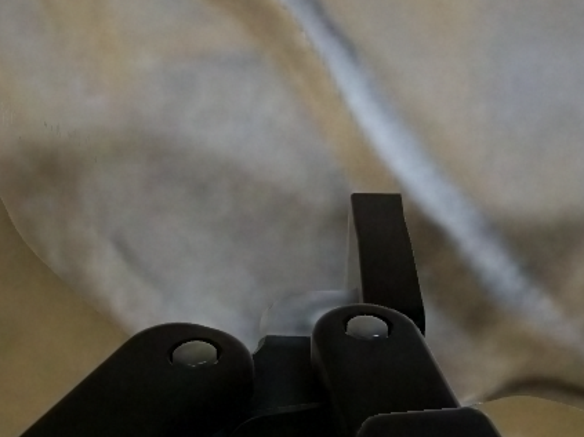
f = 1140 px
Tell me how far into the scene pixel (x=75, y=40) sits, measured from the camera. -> It's roughly 20.1 cm from the lens.
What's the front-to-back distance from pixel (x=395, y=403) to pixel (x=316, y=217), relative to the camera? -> 8.7 cm.
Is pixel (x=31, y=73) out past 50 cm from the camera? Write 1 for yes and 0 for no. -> 0
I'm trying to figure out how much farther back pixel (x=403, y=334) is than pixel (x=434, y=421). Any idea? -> It's 2.1 cm deeper.
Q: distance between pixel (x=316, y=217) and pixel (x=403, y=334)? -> roughly 7.7 cm
